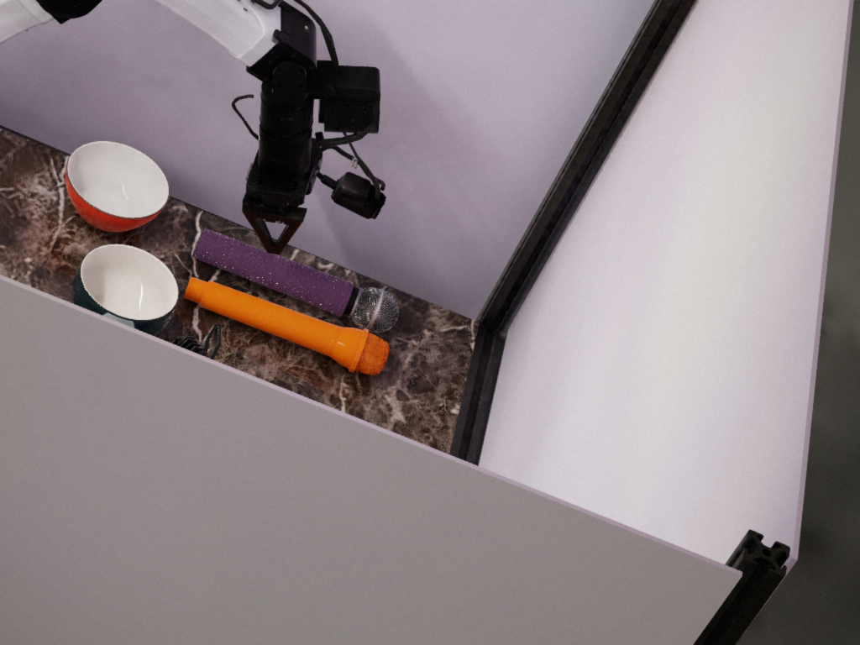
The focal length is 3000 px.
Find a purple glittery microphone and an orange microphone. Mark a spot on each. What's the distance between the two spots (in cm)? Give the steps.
Purple glittery microphone: at (380, 311), depth ≈ 336.7 cm
Orange microphone: at (275, 319), depth ≈ 331.0 cm
Offset in the image plane ≈ 11.5 cm
Depth offset = 336.7 - 331.0 = 5.7 cm
Total distance = sqrt(offset in the image plane^2 + depth offset^2) = sqrt(11.5^2 + 5.7^2) = 12.8 cm
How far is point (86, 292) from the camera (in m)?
3.19
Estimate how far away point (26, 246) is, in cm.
329.0
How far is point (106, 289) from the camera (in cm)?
327.1
